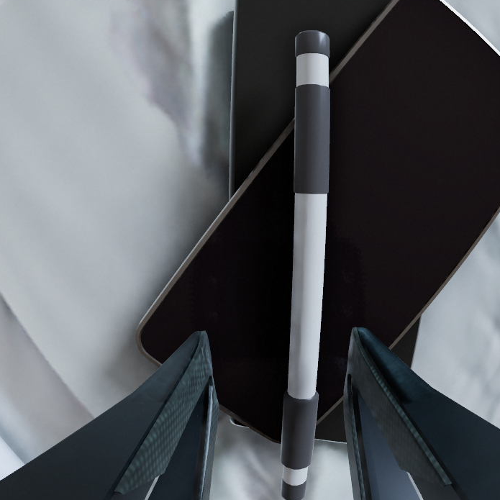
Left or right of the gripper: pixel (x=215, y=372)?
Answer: Looks like left.
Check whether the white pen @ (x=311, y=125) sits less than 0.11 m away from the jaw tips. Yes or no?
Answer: Yes.
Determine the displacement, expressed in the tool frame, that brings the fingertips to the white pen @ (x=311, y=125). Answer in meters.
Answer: Shift 0.009 m to the right, 0.052 m up and 0.030 m forward.
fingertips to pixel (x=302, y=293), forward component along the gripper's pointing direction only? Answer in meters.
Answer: About 0.016 m.
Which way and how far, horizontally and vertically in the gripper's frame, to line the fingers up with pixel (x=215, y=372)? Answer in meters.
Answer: To center pixel (x=215, y=372) on the tool axis, the gripper moves 0.020 m to the left and 0.026 m down.
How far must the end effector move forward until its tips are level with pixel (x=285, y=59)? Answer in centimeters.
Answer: 5.7 cm in the pointing direction.
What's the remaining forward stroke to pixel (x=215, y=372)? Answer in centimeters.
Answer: Looks like 1.5 cm.
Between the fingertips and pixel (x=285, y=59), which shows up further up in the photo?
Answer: Pixel (x=285, y=59) is further up in the photo.
